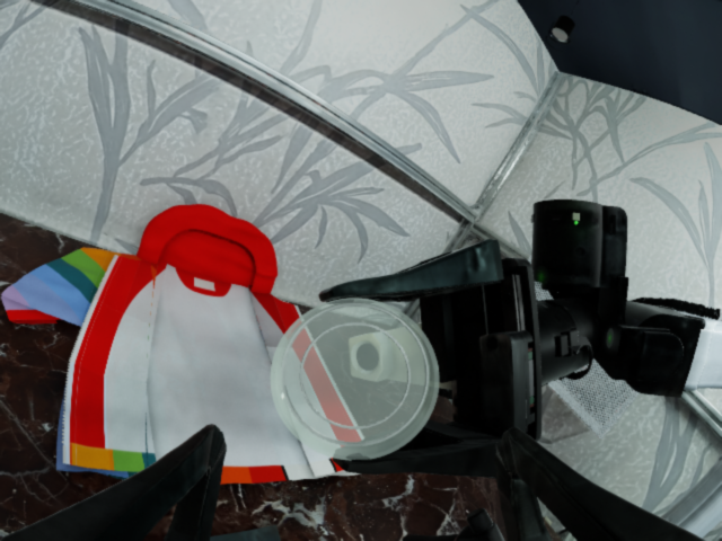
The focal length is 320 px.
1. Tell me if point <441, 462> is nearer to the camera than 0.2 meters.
yes
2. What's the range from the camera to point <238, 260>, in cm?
Roughly 58.1 centimeters.
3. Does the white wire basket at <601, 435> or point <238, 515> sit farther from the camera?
It would be the white wire basket at <601, 435>.
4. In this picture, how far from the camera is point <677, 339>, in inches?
Close to 5.3 inches.
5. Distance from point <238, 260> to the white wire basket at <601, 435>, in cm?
Roughly 72.8 centimeters in a straight line.
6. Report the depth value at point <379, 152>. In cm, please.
59.5 centimeters.
